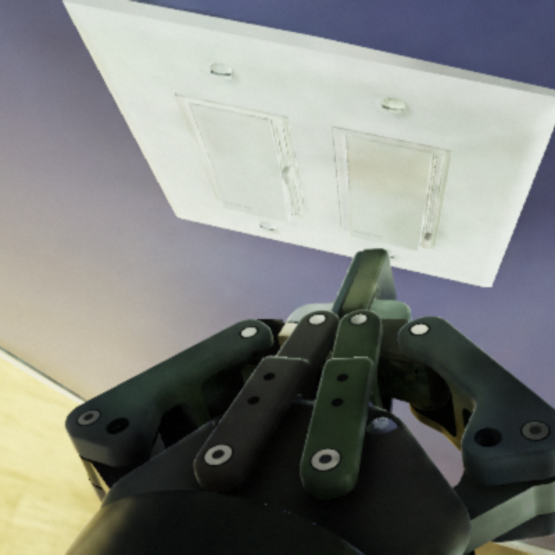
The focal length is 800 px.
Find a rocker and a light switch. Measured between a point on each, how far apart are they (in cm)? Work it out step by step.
Rocker: pixel (249, 164), depth ≈ 25.3 cm
Light switch: pixel (466, 203), depth ≈ 24.2 cm
Difference in the image plane ≈ 6.8 cm
Depth difference = 25.3 − 24.2 = 1.1 cm
Distance = √(difference in the image plane² + depth difference²) = √(6.8² + 1.1²) = 6.9 cm
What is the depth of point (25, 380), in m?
1.480
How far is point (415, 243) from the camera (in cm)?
27.0
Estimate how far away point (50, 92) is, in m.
0.265
